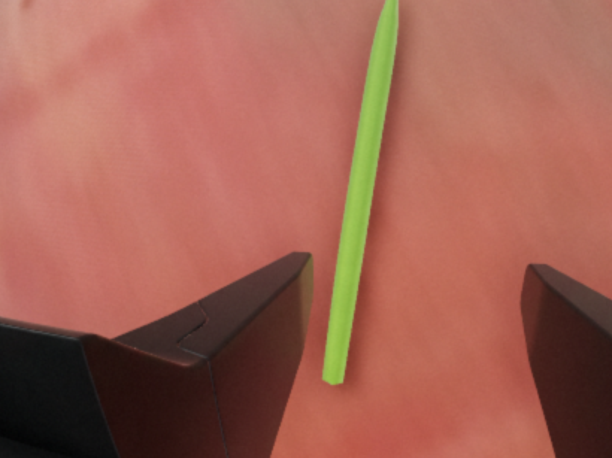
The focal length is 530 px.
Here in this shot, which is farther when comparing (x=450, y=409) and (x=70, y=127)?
(x=70, y=127)

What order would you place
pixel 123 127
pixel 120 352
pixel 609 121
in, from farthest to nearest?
pixel 123 127, pixel 609 121, pixel 120 352

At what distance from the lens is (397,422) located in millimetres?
130

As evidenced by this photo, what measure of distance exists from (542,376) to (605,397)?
0.024m

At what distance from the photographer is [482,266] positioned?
131 mm

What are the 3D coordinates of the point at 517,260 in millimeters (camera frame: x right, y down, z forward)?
(54, 8, 129)

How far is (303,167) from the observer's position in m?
0.140

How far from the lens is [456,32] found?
137 mm

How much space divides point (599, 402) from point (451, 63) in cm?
10.1

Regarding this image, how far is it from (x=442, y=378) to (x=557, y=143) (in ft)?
0.231

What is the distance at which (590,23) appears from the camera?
0.131 m

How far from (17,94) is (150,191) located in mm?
64

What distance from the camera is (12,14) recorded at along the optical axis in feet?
0.531

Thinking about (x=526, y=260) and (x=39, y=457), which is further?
(x=526, y=260)

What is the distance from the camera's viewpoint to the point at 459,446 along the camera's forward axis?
0.127 m

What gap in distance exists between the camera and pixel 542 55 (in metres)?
0.133

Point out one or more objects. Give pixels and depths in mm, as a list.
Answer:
- green leaf (357,200): 134 mm

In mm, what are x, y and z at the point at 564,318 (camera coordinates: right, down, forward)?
(43, 15, 80)
